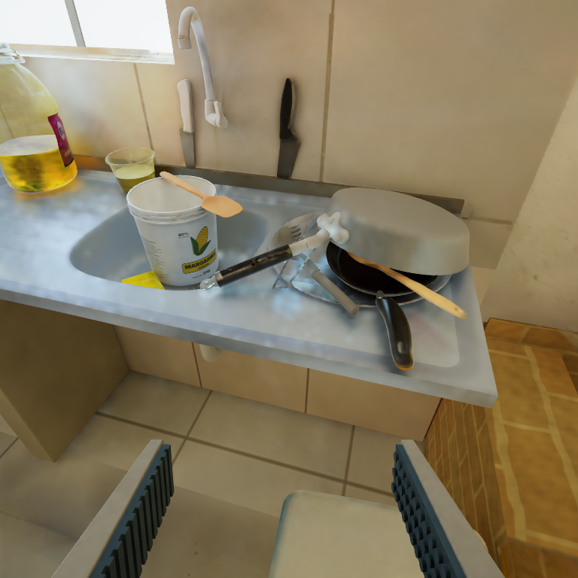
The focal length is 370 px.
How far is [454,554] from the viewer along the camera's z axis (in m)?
0.087

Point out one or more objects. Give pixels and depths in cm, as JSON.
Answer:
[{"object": "light tan spatula", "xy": [415, 285], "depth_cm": 58.9}, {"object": "grey pan", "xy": [415, 239], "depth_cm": 59.8}, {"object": "black handled knife", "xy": [287, 152], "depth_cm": 89.4}]

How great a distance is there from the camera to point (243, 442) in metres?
1.415

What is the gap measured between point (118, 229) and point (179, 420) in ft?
2.951

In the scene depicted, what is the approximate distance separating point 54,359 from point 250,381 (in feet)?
2.280

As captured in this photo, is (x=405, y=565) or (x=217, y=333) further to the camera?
(x=405, y=565)

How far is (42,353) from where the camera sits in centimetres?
119.8

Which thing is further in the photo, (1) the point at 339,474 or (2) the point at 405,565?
(1) the point at 339,474

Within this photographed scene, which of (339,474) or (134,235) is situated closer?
(134,235)

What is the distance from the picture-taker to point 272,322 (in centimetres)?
58.1

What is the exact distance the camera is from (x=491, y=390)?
47.3 centimetres

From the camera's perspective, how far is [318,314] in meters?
0.597

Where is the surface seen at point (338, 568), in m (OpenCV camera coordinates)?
(0.085, 0.481, 0.637)

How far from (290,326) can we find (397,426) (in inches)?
40.75

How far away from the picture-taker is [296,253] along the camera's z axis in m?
0.658

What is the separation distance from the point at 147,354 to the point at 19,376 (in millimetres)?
495

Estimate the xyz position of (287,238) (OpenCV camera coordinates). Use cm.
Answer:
(-0.2, -10.4, 77.1)

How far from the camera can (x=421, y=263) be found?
1.985ft
